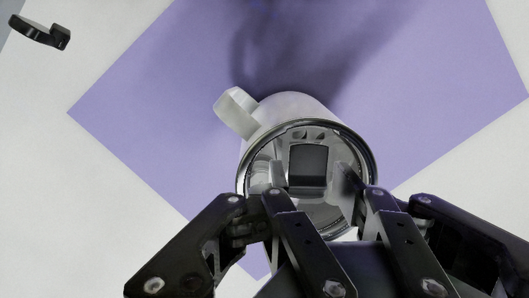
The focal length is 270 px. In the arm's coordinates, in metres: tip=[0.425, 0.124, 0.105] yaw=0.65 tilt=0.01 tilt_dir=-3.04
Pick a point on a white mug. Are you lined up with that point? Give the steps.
White mug: pixel (233, 107)
Spot straight below the gripper: (297, 152)
Error right in the picture ≈ -0.045 m
Error up in the picture ≈ 0.039 m
Picture right, in the arm's axes = (cos(yaw), sin(yaw)) = (cos(0.65), sin(0.65)) = (0.796, 0.605)
Picture up, in the arm's axes = (-sin(yaw), cos(yaw)) = (-0.605, 0.796)
Move = error right * picture right + error up * picture up = -0.045 * (0.796, 0.605) + 0.039 * (-0.605, 0.796) = (-0.059, 0.004) m
Goal = tip + move = (0.425, 0.124) + (-0.059, 0.004) = (0.366, 0.128) m
Distance to move = sqrt((-0.059)^2 + 0.004^2) = 0.059 m
Lined up (within 0.02 m)? 0.059 >= 0.02, so no
